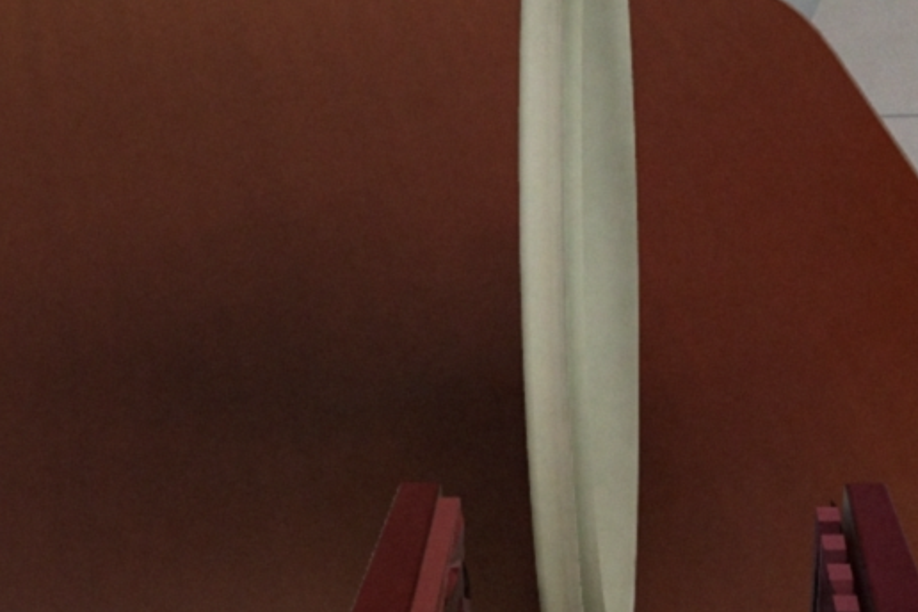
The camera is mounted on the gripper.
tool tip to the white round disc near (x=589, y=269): 56 mm
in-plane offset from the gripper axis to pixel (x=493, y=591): 36 mm to the left, 125 mm down
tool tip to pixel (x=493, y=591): 194 mm
